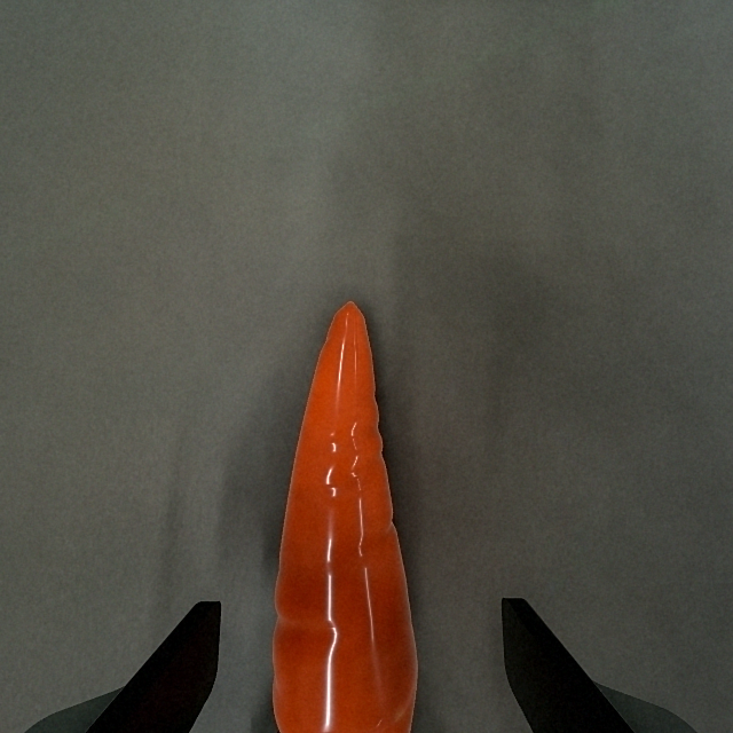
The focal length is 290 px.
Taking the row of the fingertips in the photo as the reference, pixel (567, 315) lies above it.
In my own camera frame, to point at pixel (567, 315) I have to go up.
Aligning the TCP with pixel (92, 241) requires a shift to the left.
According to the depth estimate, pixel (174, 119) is 5 in from the camera.
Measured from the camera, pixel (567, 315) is 5 in away.
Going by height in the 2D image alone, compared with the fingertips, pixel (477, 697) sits lower.
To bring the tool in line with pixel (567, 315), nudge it right.
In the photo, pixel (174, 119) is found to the left of the gripper.
